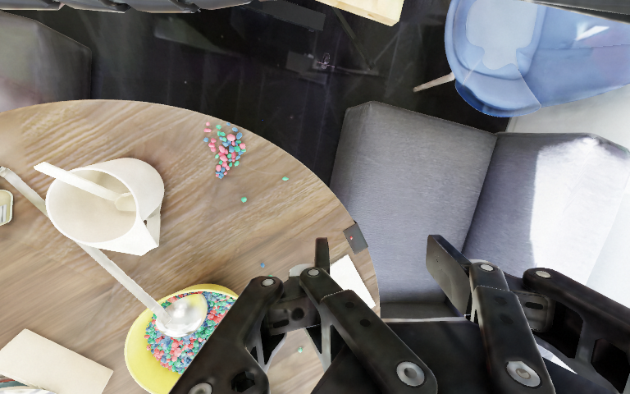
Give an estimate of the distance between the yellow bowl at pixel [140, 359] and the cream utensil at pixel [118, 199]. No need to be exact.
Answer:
~0.2 m.
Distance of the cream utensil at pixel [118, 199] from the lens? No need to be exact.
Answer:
~0.3 m.
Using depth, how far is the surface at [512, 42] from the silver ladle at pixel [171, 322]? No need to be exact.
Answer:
~1.7 m.
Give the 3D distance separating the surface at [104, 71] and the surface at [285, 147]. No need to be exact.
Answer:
~0.8 m.
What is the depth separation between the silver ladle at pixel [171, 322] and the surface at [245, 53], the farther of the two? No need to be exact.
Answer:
~1.0 m.
